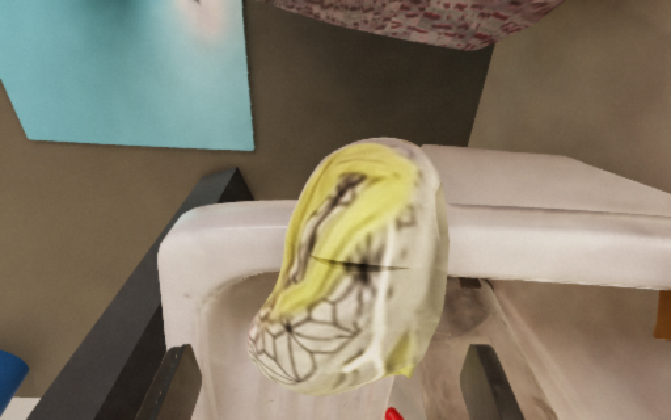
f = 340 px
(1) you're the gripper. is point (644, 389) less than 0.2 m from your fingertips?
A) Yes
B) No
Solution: B
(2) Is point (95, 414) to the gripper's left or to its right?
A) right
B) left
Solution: B
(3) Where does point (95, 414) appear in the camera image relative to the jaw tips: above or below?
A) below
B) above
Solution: A
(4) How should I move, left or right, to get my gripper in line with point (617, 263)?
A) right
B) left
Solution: A
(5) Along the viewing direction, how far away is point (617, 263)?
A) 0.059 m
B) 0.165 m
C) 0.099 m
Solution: B
